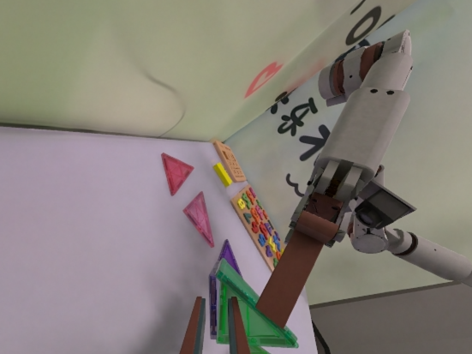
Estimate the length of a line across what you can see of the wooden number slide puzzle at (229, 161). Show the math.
Actual span ≈ 13.9 cm
Opposite edges: (219, 141), (240, 182)
Span in the image = √((240 − 219)² + (182 − 141)²) = 46 px
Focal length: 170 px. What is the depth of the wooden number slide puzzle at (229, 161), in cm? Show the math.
Depth = focal length × actual span / span in the image = 170 × 13.9 / 46 = 51.4 cm
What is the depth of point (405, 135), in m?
0.445
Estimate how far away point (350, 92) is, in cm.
24.4
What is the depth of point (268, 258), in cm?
41.9
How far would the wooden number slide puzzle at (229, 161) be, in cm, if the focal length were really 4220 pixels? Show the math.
Depth = focal length × actual span / span in the image = 4220 × 13.9 / 46 = 1275.2 cm
